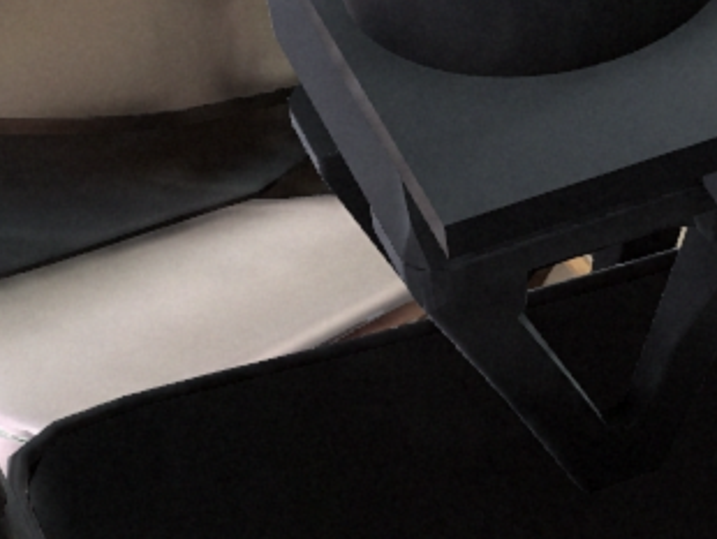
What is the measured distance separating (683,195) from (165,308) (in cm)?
21.7

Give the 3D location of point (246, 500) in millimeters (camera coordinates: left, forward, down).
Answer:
(18, 491, 36)

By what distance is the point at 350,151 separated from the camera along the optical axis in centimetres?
46.9

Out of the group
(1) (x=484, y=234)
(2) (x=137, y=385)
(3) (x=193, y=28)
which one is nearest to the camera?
(1) (x=484, y=234)

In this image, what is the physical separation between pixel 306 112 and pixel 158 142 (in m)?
0.262

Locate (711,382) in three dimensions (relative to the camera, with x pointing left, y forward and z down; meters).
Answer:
(-0.058, 0.519, 0.019)

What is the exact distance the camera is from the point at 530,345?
0.474 meters

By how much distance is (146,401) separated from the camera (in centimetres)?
47.8

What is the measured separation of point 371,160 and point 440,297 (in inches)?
0.95

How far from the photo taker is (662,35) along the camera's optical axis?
0.437 metres

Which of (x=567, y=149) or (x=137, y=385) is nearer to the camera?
(x=567, y=149)

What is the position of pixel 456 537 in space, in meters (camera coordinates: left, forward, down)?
(-0.016, 0.515, 0.044)

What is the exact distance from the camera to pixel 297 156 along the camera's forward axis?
73.0cm

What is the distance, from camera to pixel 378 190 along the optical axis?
0.459 metres

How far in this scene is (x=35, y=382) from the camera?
0.621 meters

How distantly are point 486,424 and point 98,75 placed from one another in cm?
21.6

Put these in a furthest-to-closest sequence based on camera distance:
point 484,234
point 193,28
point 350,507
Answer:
1. point 193,28
2. point 350,507
3. point 484,234

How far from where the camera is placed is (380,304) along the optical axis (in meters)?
0.654

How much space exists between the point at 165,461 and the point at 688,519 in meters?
0.105

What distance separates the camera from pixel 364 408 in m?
0.495

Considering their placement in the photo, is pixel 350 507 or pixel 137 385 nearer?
pixel 350 507

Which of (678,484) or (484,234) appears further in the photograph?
(678,484)

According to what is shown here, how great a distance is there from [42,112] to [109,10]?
2.7cm
